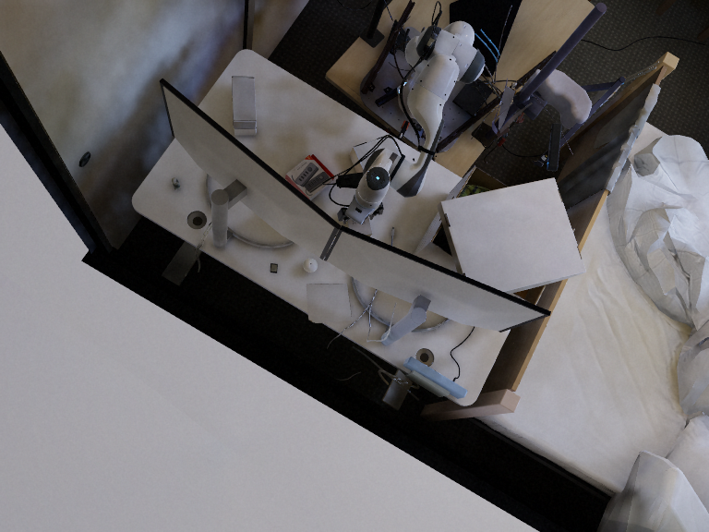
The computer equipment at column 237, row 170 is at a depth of 1.90 metres.
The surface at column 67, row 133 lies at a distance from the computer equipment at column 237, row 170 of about 0.57 metres.
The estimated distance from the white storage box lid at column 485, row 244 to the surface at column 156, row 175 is 1.12 metres.
